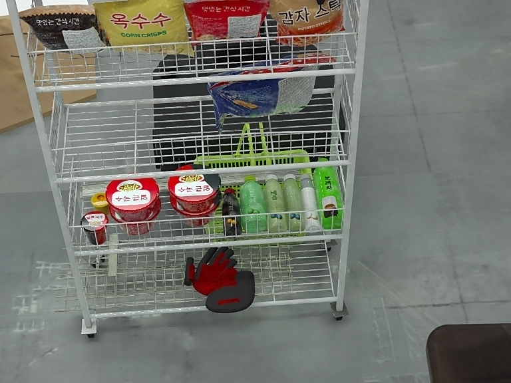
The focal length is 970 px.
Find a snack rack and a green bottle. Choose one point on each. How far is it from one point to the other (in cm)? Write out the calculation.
Snack rack: pixel (339, 306), depth ≈ 264.7 cm
Green bottle: pixel (249, 194), depth ≈ 244.9 cm
Difference across the image ≈ 39.3 cm
Depth difference = 264.7 − 244.9 = 19.8 cm
Total distance = √(difference across the image² + depth difference²) = √(39.3² + 19.8²) = 44.0 cm
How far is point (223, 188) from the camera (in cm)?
298.0
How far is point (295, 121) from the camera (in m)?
2.934
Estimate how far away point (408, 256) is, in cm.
286.7
